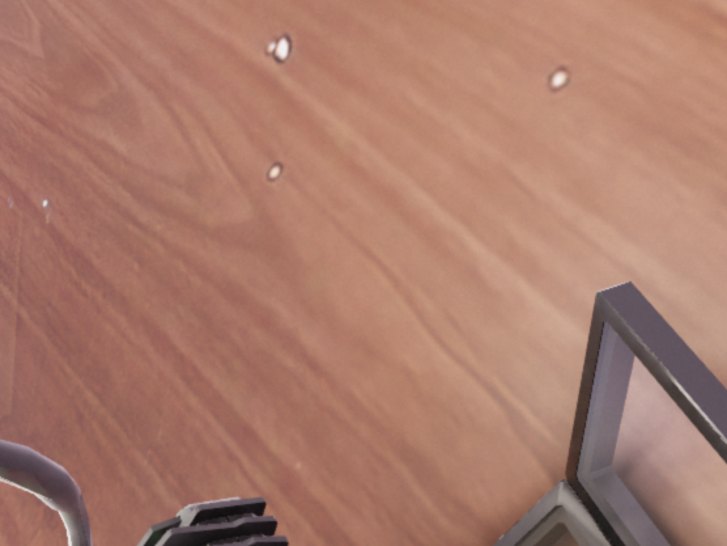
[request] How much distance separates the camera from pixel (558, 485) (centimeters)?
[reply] 32.8 cm or so.
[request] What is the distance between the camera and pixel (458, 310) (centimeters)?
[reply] Around 38.6 cm.
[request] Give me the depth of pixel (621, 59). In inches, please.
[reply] 15.0 in from the camera.
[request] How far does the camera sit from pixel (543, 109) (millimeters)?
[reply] Roughly 394 mm.
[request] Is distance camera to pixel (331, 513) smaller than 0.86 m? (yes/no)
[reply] yes
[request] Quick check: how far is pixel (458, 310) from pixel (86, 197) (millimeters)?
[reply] It's about 221 mm.
